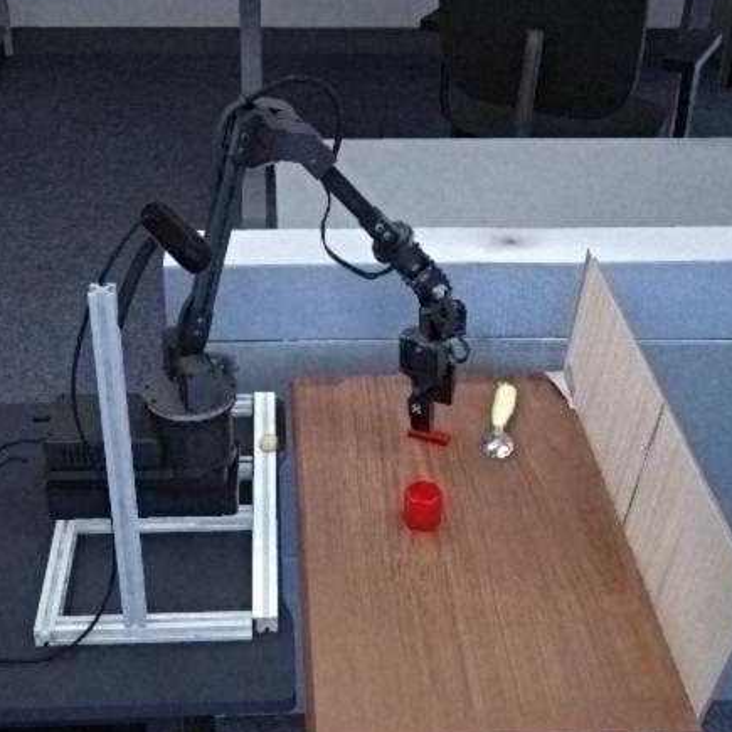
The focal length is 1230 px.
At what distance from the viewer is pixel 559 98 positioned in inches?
109.31

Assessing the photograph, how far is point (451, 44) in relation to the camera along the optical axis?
2.815m

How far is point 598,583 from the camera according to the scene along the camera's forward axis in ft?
4.040

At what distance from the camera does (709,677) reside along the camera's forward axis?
1052 millimetres

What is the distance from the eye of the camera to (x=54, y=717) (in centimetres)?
109.8

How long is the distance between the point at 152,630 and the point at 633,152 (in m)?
1.422

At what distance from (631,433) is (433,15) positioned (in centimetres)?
192.3

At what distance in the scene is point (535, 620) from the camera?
1.182 m

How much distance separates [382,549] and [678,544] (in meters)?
0.303

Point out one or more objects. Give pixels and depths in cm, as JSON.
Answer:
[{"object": "spoon", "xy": [500, 409], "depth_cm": 147.3}, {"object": "red hexagonal prism", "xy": [429, 500], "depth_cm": 127.2}]

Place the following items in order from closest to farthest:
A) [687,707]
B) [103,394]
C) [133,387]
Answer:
[103,394], [687,707], [133,387]

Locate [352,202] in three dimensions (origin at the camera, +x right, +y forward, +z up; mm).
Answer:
(-14, 1239, 162)

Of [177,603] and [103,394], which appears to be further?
[177,603]

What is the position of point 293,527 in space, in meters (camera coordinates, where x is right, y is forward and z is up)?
(-0.105, 1.786, -0.235)

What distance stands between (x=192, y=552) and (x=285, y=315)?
42.9 centimetres

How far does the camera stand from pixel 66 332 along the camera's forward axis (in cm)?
303.5

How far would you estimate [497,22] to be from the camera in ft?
8.971

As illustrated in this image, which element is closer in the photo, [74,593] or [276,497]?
[74,593]
